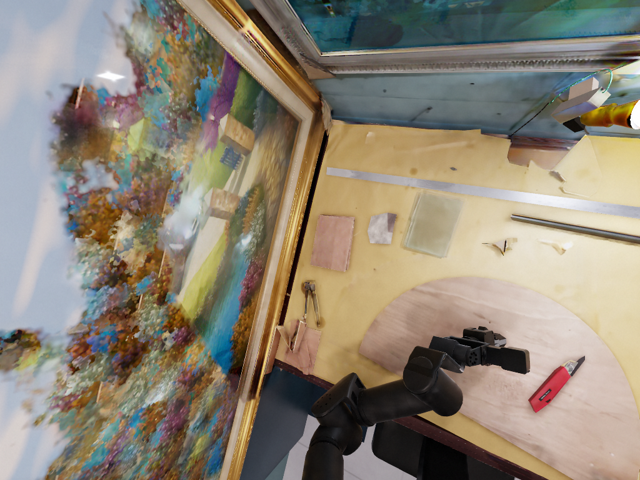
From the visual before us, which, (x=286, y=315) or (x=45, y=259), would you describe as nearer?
(x=45, y=259)

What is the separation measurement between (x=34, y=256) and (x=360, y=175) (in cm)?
83.1

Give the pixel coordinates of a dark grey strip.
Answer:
(520, 217)

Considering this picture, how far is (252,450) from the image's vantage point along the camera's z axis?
3.969 feet

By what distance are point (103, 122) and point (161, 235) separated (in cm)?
22.2

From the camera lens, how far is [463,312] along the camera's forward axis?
839mm

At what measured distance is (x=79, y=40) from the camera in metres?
0.417

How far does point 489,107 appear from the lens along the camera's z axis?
78.5 centimetres

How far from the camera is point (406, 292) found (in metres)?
0.903

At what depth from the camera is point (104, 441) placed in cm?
57.4

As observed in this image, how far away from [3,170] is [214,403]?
75.2cm

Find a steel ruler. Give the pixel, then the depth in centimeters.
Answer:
(567, 203), 77.6 centimeters

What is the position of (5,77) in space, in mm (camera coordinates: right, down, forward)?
(-383, -198, 361)

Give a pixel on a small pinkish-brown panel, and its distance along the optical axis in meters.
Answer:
(327, 237), 1.006 meters

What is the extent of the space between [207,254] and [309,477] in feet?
1.685

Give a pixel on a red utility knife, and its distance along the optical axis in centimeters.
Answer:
(540, 401), 74.2 centimeters

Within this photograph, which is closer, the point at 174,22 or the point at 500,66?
the point at 174,22

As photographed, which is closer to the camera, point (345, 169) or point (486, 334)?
point (486, 334)

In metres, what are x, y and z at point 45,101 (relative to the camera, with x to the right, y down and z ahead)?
(-0.369, -0.186, 0.398)

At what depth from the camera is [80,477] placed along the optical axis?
547mm

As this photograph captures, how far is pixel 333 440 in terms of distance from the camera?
0.665 meters
